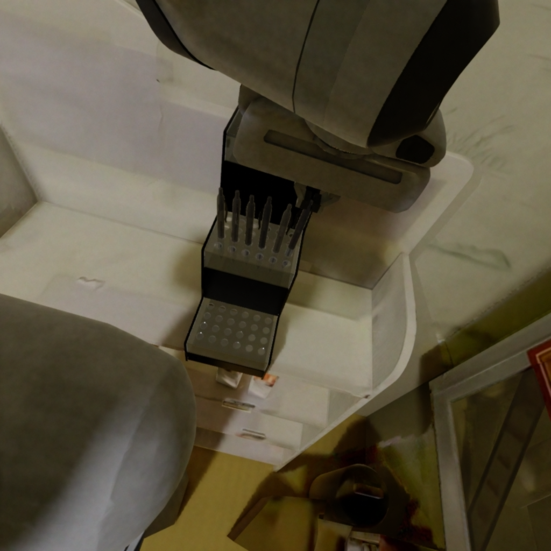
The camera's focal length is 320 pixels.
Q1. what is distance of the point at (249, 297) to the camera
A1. 52.3 centimetres

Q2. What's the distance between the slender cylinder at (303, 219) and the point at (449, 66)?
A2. 27.6 centimetres

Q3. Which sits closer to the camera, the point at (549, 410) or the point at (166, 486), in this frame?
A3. The point at (166, 486)

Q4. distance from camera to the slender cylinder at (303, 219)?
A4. 41.0 centimetres

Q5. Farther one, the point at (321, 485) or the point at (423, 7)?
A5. The point at (321, 485)

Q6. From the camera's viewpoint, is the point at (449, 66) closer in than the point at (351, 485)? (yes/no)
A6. Yes

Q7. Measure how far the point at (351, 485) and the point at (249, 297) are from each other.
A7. 83.4 centimetres

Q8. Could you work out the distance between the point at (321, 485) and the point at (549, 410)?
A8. 94.9 centimetres

